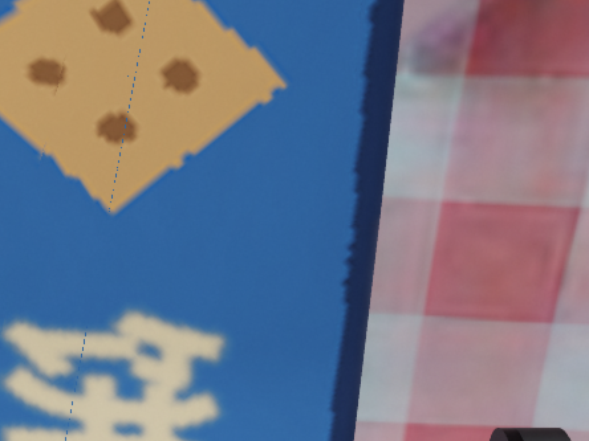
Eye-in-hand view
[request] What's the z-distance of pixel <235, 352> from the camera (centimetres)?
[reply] The depth is 9.9 centimetres.
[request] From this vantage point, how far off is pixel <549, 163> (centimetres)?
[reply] I'd estimate 25.4 centimetres.
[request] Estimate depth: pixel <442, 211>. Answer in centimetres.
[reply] Approximately 25.7 centimetres.
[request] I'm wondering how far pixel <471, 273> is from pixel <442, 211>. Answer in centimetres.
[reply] I get 1.9 centimetres.
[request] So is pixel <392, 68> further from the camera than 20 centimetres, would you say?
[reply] no
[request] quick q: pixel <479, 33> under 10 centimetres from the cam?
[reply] no
